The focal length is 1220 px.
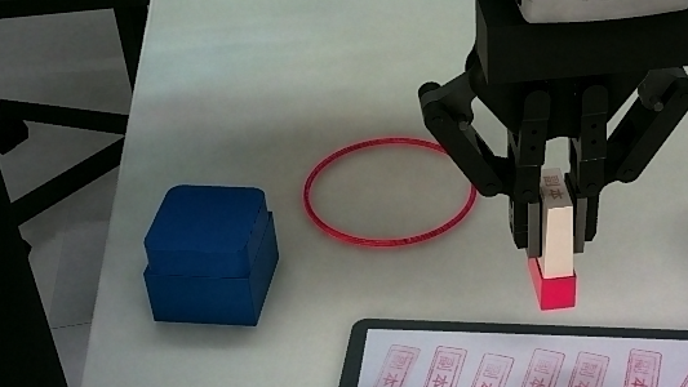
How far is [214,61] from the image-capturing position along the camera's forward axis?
96.8 cm

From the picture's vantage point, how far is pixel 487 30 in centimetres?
45.0

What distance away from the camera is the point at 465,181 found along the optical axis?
81.9 centimetres

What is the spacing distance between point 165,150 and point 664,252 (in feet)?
1.17

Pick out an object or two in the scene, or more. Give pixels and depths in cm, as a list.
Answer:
- blue block [209,277]: 70.6 cm

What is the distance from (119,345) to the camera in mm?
724

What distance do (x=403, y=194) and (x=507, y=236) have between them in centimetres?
8.2

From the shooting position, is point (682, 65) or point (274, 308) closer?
point (682, 65)

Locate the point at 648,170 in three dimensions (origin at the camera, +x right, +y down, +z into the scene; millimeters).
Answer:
(205, -15, 810)

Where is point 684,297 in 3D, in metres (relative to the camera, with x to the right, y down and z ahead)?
(0.202, 0.062, 0.711)

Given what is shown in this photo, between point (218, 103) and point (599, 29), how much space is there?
1.651ft

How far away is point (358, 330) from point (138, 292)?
143 millimetres

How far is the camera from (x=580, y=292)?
0.72 meters

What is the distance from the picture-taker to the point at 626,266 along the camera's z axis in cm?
73.7

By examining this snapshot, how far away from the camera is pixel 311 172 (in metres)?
0.84

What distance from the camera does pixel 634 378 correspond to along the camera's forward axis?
0.66 m
